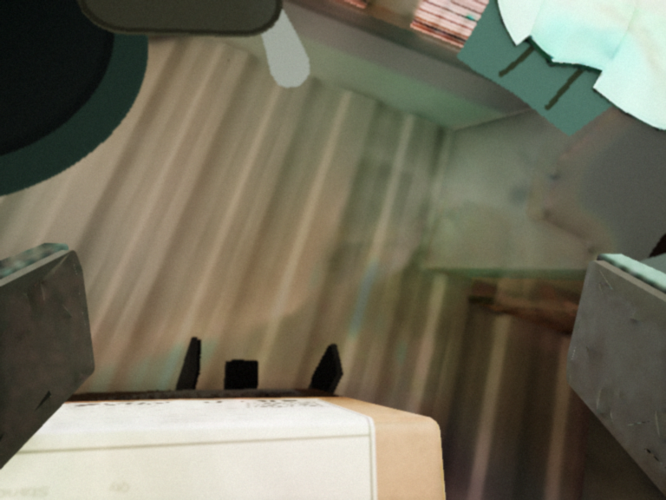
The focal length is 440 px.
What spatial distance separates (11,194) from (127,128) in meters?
0.05

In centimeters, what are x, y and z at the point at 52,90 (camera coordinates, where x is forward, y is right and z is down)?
(19.4, -12.5, -7.1)

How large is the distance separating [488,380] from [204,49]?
0.21m

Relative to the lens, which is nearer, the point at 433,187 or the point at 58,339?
the point at 58,339

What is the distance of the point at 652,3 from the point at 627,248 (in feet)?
0.55

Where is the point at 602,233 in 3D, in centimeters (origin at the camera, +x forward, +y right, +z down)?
(23.0, 14.2, -0.8)

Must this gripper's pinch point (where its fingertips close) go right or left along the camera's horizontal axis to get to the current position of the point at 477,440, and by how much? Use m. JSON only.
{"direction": "right", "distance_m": 0.063}

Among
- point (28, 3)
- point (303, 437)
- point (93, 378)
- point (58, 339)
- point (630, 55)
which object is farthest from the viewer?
point (630, 55)

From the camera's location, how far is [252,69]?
8.52 inches

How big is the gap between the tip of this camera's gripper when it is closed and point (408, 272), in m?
0.13

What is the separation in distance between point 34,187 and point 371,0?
19.3cm

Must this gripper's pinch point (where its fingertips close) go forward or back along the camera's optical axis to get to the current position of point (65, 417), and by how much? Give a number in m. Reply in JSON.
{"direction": "forward", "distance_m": 0.025}

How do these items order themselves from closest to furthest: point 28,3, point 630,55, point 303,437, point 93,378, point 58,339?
point 58,339 → point 303,437 → point 93,378 → point 28,3 → point 630,55

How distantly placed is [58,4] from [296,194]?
14.4 centimetres

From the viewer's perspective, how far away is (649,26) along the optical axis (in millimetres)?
269

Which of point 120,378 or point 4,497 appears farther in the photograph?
point 120,378

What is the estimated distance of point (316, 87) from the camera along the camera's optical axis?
22.1 cm

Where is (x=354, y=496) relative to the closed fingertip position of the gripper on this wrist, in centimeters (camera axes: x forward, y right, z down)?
(1.2, 0.5, 3.9)

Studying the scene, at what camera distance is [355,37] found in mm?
233

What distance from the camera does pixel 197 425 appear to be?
0.09 m

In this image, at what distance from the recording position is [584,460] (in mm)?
195

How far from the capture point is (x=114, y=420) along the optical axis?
9.4cm

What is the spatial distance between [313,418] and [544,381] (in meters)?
0.15

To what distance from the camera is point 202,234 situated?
190 mm

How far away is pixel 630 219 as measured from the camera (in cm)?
23.6

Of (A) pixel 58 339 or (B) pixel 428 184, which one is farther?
(B) pixel 428 184

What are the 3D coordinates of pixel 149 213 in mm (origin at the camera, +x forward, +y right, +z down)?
(188, -79, -15)
